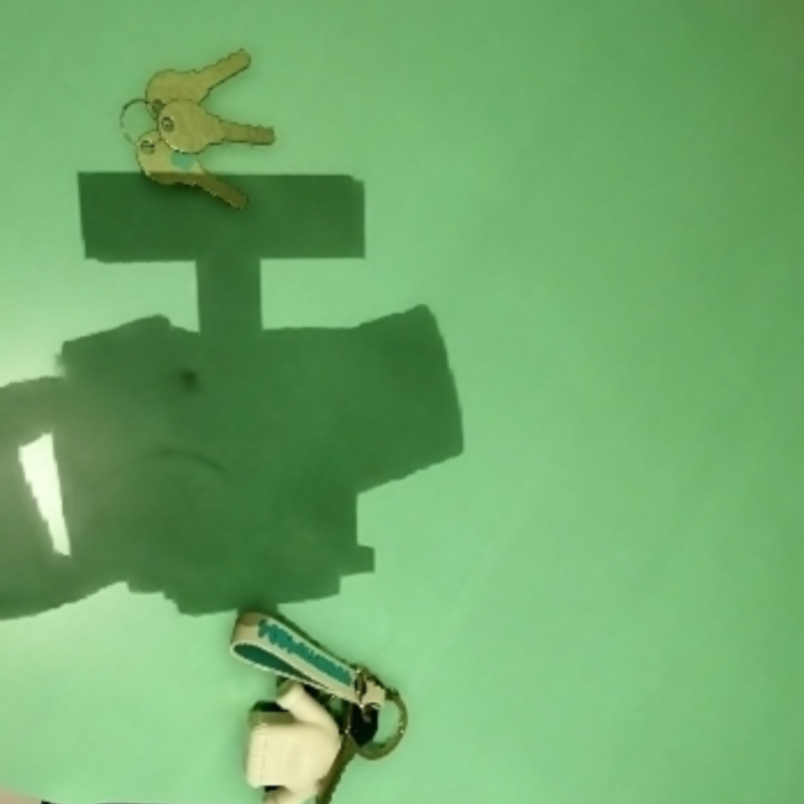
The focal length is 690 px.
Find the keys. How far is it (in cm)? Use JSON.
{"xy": [164, 155], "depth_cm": 25.7}
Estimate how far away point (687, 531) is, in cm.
37.2
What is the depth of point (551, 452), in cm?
33.6
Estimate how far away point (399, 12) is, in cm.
27.9
